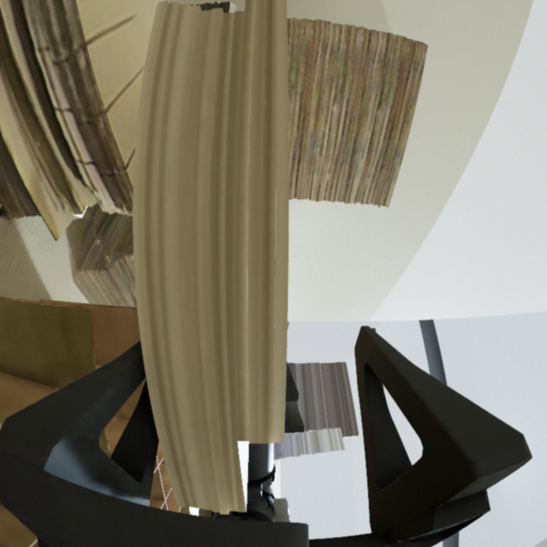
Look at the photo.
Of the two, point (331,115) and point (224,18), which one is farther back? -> Point (331,115).
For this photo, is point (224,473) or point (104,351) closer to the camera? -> Point (224,473).
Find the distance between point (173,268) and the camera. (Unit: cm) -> Roughly 8.3 centimeters.
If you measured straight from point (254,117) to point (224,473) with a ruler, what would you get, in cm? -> Roughly 12.2 centimeters.
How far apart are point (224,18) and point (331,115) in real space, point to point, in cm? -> Roughly 43.2 centimeters.
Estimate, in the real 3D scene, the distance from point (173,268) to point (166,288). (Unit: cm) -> Roughly 0.6 centimeters.
